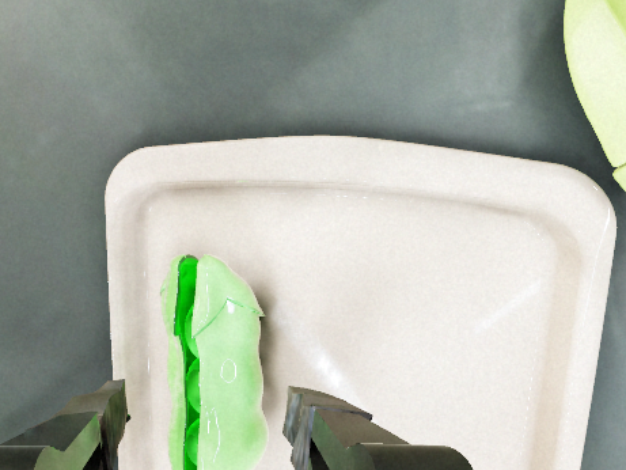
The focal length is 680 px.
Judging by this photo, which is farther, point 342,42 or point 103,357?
point 103,357

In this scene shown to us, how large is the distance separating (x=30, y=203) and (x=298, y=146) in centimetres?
10.5

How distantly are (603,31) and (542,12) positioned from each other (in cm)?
2.7

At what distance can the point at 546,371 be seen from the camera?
0.22 meters

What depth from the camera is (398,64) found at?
0.20m

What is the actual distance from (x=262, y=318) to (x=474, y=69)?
0.331 ft

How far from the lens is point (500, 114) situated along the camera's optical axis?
0.20m

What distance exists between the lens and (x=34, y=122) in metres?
0.23

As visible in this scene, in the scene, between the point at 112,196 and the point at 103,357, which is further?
the point at 103,357

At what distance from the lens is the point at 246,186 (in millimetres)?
218

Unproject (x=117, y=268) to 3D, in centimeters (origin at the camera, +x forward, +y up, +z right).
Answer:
(22.5, -1.1, -6.7)

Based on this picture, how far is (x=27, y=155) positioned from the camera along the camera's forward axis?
23.2cm

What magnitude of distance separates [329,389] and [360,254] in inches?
1.93

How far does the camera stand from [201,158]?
20.8cm

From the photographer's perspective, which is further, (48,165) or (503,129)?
(48,165)

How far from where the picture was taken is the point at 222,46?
210 mm

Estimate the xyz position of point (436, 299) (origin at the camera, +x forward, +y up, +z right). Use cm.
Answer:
(21.9, -2.0, 3.7)
